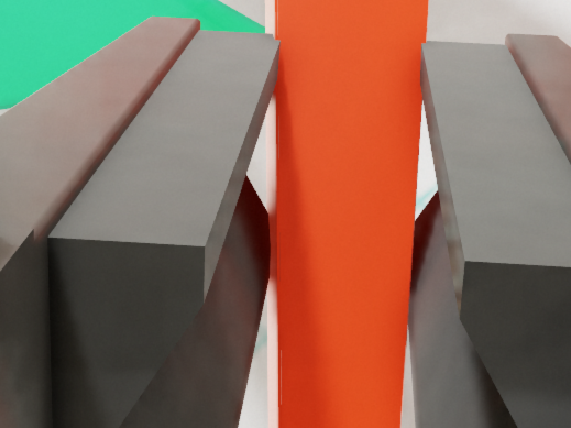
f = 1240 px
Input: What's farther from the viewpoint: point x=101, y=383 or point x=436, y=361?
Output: Between point x=101, y=383 and point x=436, y=361, the object deeper in the scene is point x=436, y=361.
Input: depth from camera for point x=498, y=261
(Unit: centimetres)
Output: Seen from the camera, point x=498, y=261 lies at a depth of 5.8 cm.
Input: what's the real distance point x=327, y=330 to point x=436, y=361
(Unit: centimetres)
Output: The segment joining point x=327, y=330 and point x=436, y=361 has a length of 1.5 cm.
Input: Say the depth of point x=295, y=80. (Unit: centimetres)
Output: The camera sees point x=295, y=80 at a depth of 10.7 cm.
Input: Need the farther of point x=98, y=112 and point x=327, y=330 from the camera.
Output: In terms of distance to the camera, between point x=98, y=112 and point x=327, y=330 the larger belongs to point x=327, y=330.
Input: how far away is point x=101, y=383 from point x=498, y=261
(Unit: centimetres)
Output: Point x=101, y=383 lies at a distance from point x=498, y=261 of about 2.0 cm.
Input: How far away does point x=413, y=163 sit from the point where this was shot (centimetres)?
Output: Point x=413, y=163 has a depth from the camera of 10.4 cm.
